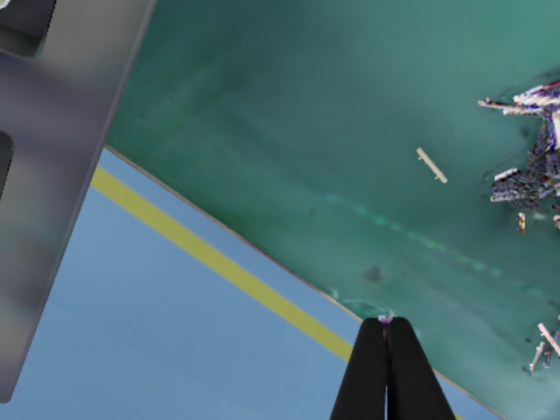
(1) please estimate depth for the point at (135, 5)
Solution: 162 mm
(2) What distance is the point at (512, 20) from the camera at?
Solution: 315 mm
(3) How far back from the lens is the point at (432, 352)?
Solution: 456 mm
(4) the depth at the point at (504, 325)?
Solution: 439 mm
(5) Out of the point at (281, 90) and the point at (16, 49), which one is the farther away?
Solution: The point at (281, 90)
